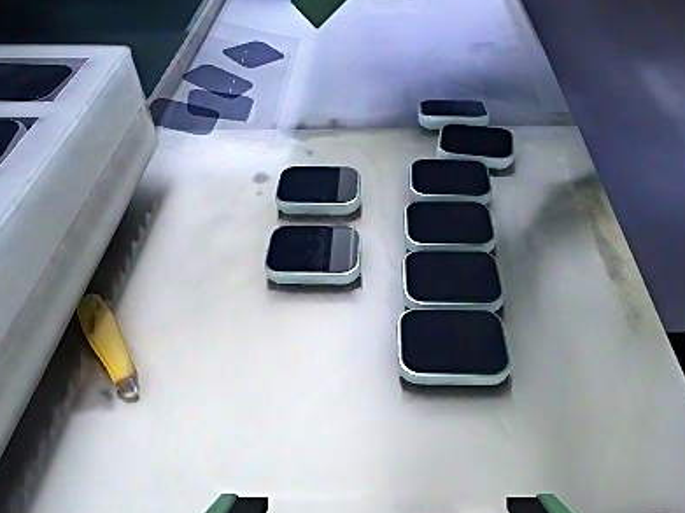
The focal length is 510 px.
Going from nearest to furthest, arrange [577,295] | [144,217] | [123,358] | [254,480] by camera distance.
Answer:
[254,480] < [123,358] < [577,295] < [144,217]

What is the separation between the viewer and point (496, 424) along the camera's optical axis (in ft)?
0.659

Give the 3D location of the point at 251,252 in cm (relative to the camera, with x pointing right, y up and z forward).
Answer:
(-4.8, 0.1, 28.0)

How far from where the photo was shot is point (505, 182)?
316mm

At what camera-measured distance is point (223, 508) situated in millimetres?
117

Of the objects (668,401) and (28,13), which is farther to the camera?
(28,13)

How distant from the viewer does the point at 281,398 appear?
215mm

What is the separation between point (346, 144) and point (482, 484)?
0.238 meters

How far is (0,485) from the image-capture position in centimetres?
19.5

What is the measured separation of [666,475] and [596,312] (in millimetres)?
81

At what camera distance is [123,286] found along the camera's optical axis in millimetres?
266

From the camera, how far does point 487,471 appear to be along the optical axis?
0.187m

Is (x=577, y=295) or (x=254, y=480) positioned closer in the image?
(x=254, y=480)

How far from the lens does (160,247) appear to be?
0.286 metres

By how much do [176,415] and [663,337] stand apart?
0.220 m

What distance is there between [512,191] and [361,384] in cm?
16.3

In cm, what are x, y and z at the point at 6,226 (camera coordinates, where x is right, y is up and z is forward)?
(-11.0, 0.9, 17.8)
